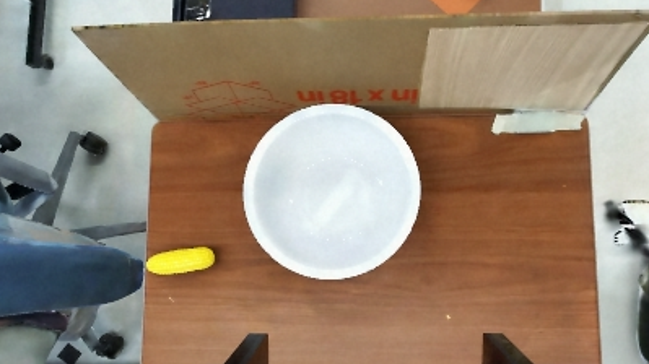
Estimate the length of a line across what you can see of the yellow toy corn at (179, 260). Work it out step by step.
True size ≈ 8.8 cm
Edge pixels: (146, 266), (214, 255)
Apparent size = √((214 − 146)² + (266 − 255)²) = 69 px
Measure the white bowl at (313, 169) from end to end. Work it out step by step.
True size ≈ 20.8 cm
Edge pixels: (243, 191), (419, 191)
Apparent size = 419 − 243 = 176 px
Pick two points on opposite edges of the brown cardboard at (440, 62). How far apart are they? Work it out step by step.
True size ≈ 60.0 cm
Edge pixels: (110, 71), (627, 58)
Apparent size = √((627 − 110)² + (71 − 58)²) = 517 px
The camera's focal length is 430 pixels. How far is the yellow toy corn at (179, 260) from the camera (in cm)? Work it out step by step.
Depth = focal length × true size ÷ apparent size = 430 × 8.8 ÷ 69 = 54.8 cm
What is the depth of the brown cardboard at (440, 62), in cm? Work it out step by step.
Depth = focal length × true size ÷ apparent size = 430 × 60.0 ÷ 517 = 49.9 cm
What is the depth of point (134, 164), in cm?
140.7
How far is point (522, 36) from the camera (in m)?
0.450
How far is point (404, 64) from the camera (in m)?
0.500
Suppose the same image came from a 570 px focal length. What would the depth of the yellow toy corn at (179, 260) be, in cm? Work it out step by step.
Depth = focal length × true size ÷ apparent size = 570 × 8.8 ÷ 69 = 72.7 cm
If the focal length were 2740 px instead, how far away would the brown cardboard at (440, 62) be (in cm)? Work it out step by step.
Depth = focal length × true size ÷ apparent size = 2740 × 60.0 ÷ 517 = 318.0 cm
